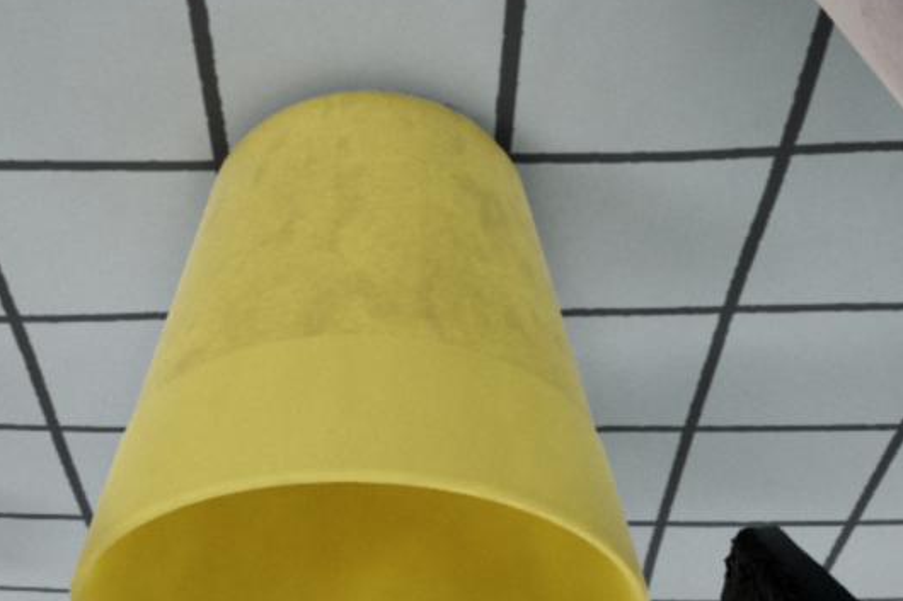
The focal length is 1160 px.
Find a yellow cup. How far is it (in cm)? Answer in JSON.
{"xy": [251, 532], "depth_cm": 19.6}
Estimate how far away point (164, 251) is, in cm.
21.7
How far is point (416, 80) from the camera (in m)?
0.18
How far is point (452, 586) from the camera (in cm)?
19.3
